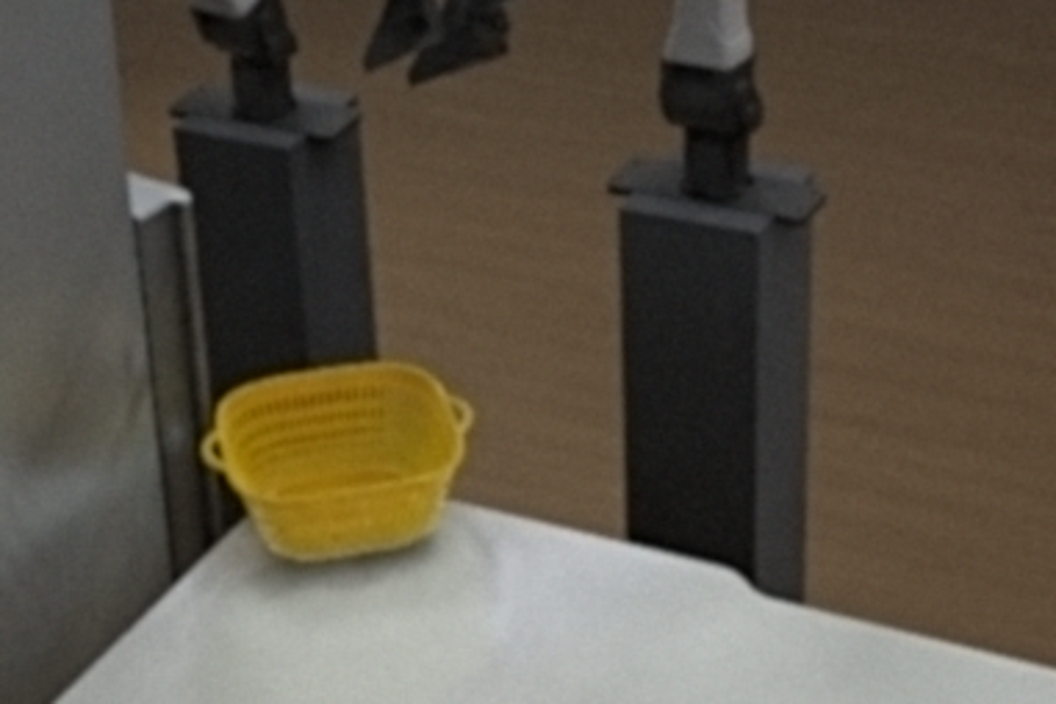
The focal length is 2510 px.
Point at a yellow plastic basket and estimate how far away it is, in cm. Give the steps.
Location: (295, 503)
Edge pixels: (230, 479), (462, 441)
Size in pixels = sqrt((462 - 230)**2 + (479 - 441)**2) = 235 px
Physical size ~ 19.5 cm
Distance from the camera = focal length * physical size / size in pixels = 2510 * 19.5 / 235 = 208.3 cm
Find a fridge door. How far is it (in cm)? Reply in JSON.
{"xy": [164, 212], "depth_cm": 204.8}
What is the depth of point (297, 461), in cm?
218.6
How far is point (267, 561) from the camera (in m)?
2.081
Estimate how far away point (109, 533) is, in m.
2.095
